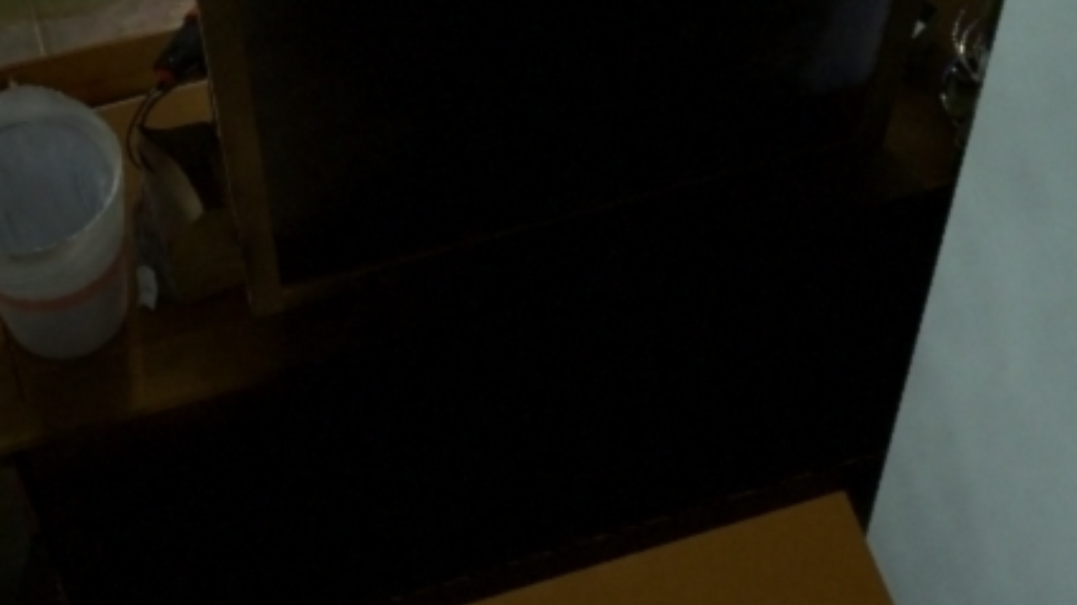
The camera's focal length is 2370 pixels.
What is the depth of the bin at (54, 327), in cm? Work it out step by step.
Real size: about 15.1 cm
Edges: (12, 331), (126, 301)
Size in pixels = sqrt((126 - 12)^2 + (331 - 301)^2) = 118 px
Depth = focal length * real size / size in pixels = 2370 * 15.1 / 118 = 303.3 cm
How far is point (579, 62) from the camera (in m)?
2.88
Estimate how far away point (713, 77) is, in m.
3.02
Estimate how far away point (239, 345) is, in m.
3.12
